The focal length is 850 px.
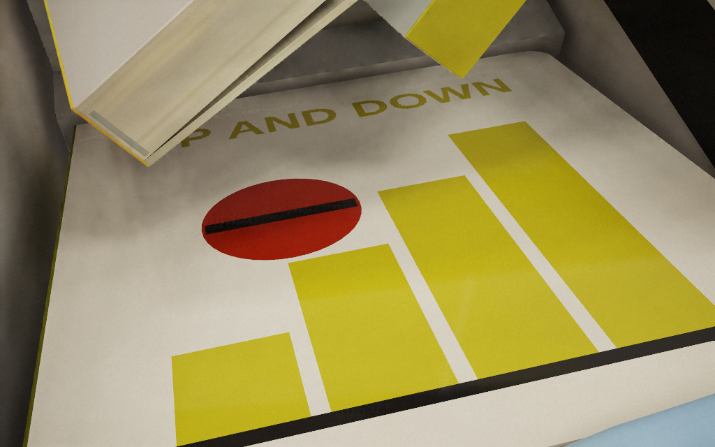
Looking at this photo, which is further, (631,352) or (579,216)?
(579,216)

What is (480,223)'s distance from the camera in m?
0.110

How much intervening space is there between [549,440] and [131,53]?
57 mm

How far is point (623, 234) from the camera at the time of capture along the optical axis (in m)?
0.105

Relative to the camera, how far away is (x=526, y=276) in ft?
0.325

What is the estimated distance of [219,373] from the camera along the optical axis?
0.089 meters

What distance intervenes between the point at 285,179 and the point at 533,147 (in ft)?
0.124

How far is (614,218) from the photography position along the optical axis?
4.27 inches

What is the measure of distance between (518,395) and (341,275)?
0.029 metres

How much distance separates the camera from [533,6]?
167 mm

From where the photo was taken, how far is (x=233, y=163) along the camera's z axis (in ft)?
0.434

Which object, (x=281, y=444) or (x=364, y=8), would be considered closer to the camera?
(x=281, y=444)

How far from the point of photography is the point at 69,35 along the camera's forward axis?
0.100 meters

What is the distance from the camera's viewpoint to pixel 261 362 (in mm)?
90

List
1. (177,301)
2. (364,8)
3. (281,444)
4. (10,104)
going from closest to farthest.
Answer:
(281,444) → (177,301) → (10,104) → (364,8)

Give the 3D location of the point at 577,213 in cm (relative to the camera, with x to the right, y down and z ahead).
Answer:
(2.9, -0.1, 11.0)

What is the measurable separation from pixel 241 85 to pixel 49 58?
0.072 meters

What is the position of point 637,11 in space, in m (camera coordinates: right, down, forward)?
(0.045, -0.034, 0.136)

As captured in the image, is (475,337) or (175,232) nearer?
(475,337)

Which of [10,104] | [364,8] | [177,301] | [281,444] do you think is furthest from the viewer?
[364,8]

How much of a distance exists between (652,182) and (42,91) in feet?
0.353

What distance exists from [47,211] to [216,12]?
2.54 inches

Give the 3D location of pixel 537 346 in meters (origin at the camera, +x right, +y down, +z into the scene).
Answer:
(0.019, 0.013, 0.088)
